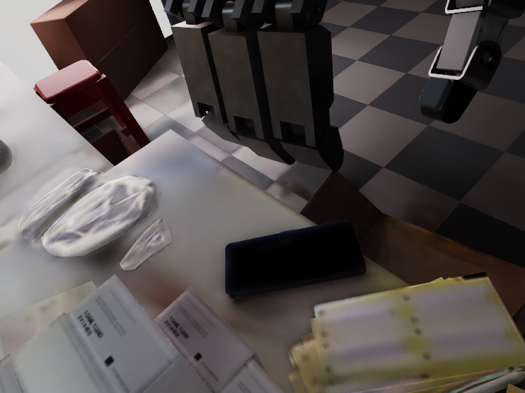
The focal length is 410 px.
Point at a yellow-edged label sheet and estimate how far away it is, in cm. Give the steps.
Pixel: (391, 338)
Edge pixels: (322, 352), (511, 316)
Span in pixels = sqrt((511 - 322)^2 + (352 - 316)^2) = 192 px
Real span: about 18.9 cm
Depth = focal length * real span / span in pixels = 410 * 18.9 / 192 = 40.4 cm
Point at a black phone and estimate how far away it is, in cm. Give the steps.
Pixel: (329, 242)
Edge pixels: (225, 271), (360, 246)
Span in pixels = sqrt((360 - 225)^2 + (271 - 246)^2) = 137 px
Real span: about 17.0 cm
Depth = focal length * real span / span in pixels = 410 * 17.0 / 137 = 50.9 cm
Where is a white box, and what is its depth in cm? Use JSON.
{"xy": [122, 352], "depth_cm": 28.5}
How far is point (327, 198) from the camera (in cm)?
103.1
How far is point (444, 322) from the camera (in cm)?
41.0
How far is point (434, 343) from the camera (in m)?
0.398
